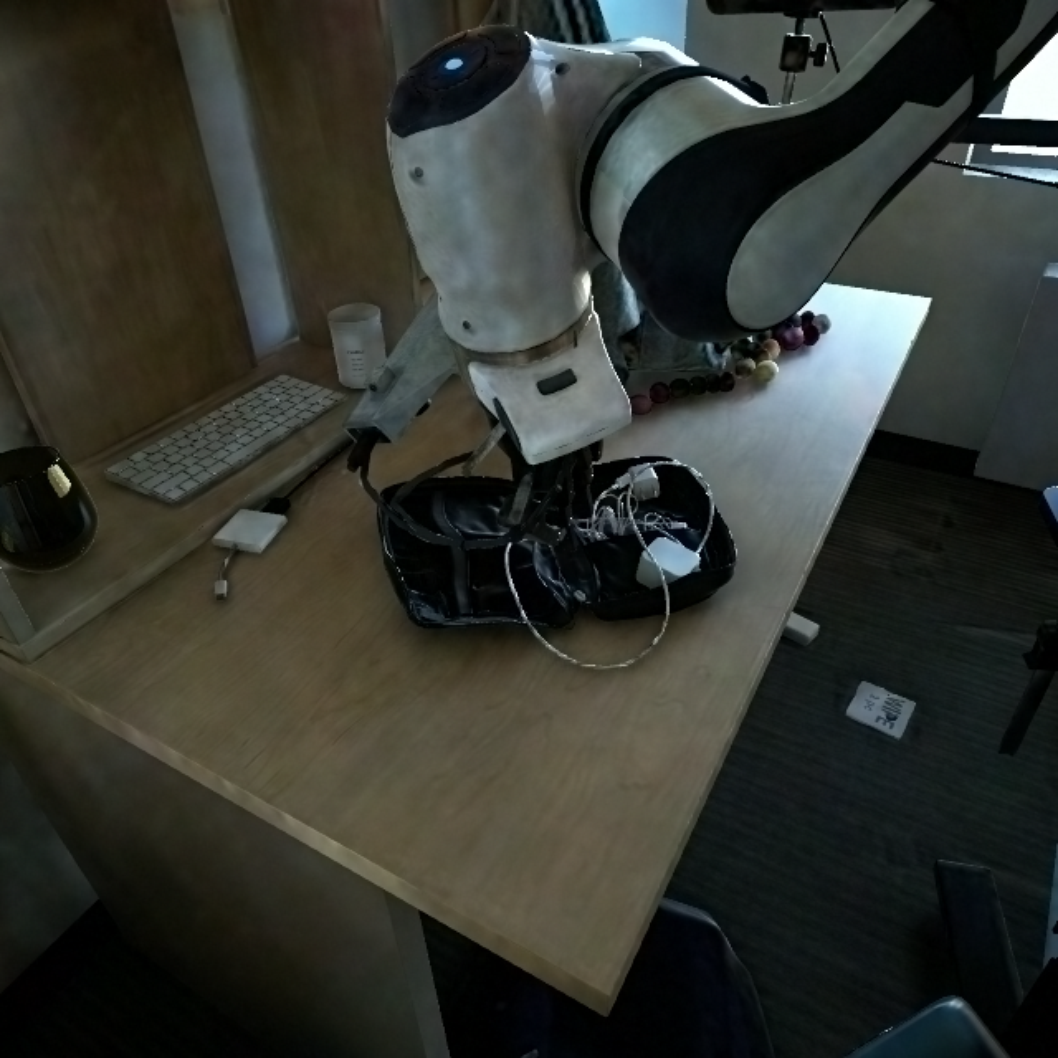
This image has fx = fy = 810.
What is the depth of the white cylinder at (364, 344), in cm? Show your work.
True span ≈ 6.3 cm
Edge pixels: (334, 349), (383, 342)
Span in the image = √((383 − 334)² + (349 − 342)²) = 49 px
Depth = focal length × true span ÷ span in the image = 810 × 6.3 ÷ 49 = 104.1 cm
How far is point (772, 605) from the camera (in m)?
0.729
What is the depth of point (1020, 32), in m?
0.344
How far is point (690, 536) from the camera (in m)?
0.790
